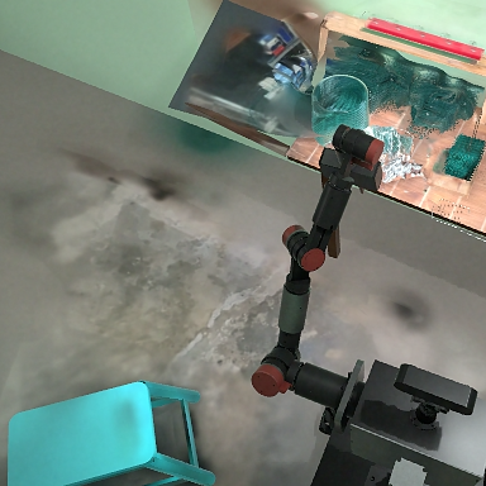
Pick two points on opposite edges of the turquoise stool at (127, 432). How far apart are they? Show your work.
Physical span ≈ 62.0 cm
Opposite edges: (9, 432), (192, 432)
Span in pixels = 192 - 9 = 183 px
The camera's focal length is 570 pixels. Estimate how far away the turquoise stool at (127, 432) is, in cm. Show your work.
Depth = focal length * physical span / span in pixels = 570 * 62.0 / 183 = 193.1 cm
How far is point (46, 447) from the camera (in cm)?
186.9
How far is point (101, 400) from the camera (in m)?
1.942
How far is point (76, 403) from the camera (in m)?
1.942
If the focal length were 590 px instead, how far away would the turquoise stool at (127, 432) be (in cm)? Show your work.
Depth = focal length * physical span / span in pixels = 590 * 62.0 / 183 = 199.9 cm
